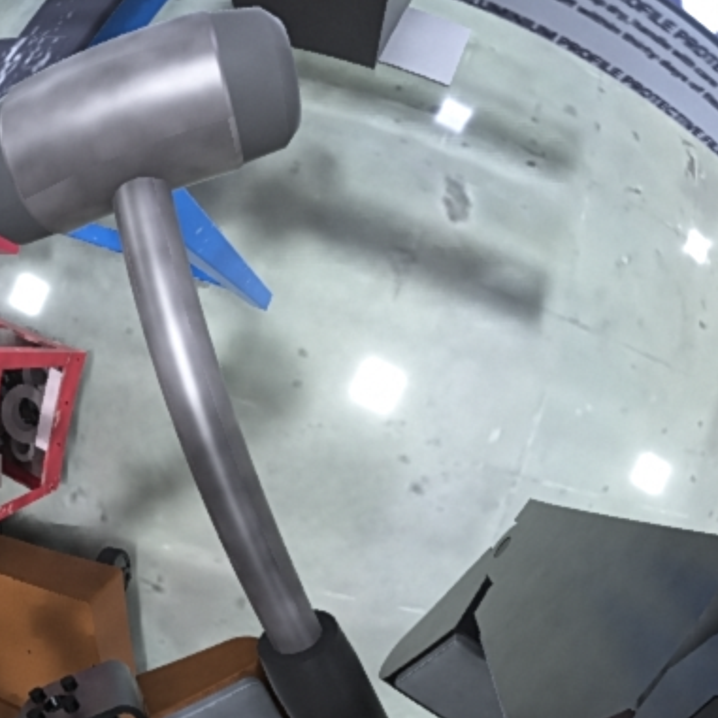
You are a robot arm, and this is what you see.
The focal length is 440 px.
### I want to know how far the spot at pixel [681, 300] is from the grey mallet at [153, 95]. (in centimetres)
Approx. 137.2 centimetres.

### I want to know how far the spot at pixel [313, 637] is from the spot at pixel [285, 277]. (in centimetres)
Approx. 92.0 centimetres.

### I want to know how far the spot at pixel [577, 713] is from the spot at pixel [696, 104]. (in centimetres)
Approx. 22.7 centimetres.

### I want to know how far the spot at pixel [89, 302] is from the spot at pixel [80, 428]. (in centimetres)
Approx. 30.6 centimetres.

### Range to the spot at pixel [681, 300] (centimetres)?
Approx. 102.1 centimetres.

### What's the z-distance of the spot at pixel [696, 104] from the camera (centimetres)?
Approx. 13.3 centimetres.

